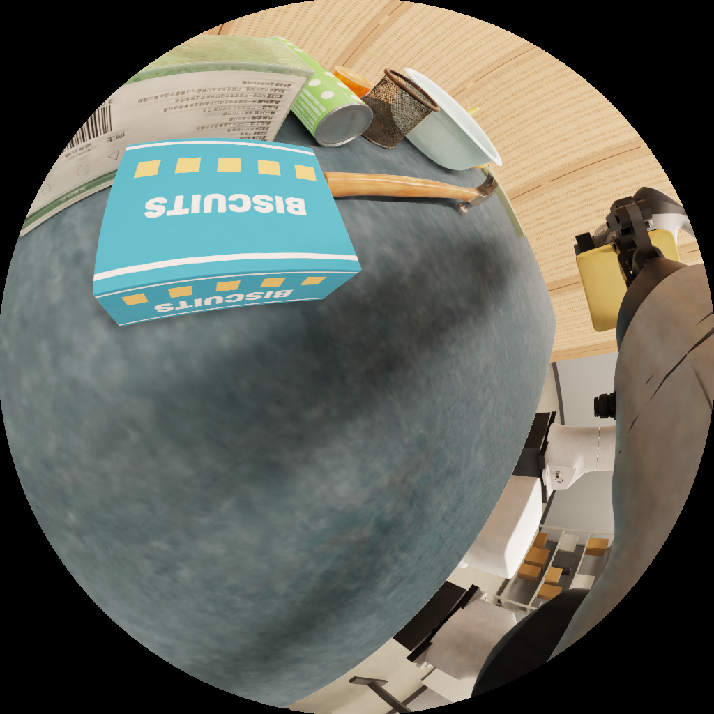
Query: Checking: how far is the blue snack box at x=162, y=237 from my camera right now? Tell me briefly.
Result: Roughly 0.078 m from the viewpoint.
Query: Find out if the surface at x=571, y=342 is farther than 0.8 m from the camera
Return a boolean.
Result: True
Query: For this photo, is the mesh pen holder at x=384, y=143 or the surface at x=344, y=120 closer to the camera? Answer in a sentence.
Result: The closer one is the surface at x=344, y=120.
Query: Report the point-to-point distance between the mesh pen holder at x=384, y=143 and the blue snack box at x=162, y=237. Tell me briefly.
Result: Roughly 0.347 m.
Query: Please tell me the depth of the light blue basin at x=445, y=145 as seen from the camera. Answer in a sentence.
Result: It's 0.285 m away.
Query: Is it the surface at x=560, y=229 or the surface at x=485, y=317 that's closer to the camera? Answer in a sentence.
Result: The surface at x=485, y=317 is closest.
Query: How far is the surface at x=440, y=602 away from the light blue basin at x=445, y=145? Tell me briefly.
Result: Around 0.754 m, point to point.
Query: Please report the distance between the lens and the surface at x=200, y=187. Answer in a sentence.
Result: It's 0.088 m away.
